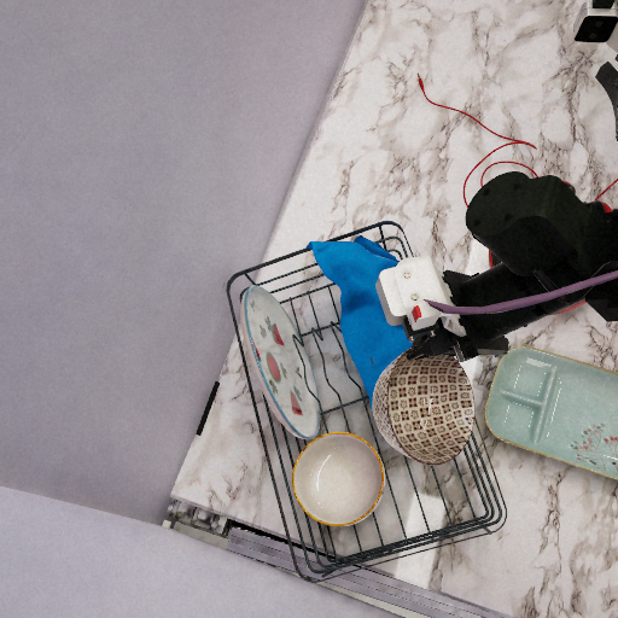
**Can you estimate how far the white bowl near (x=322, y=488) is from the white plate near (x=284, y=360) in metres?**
0.174

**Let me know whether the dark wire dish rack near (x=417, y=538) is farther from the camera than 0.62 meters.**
yep

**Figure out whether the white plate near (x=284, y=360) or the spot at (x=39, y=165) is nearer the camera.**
spot at (x=39, y=165)

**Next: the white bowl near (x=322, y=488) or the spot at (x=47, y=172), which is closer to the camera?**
spot at (x=47, y=172)

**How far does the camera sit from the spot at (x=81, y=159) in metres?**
0.591

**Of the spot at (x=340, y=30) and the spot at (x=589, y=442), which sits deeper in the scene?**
spot at (x=340, y=30)

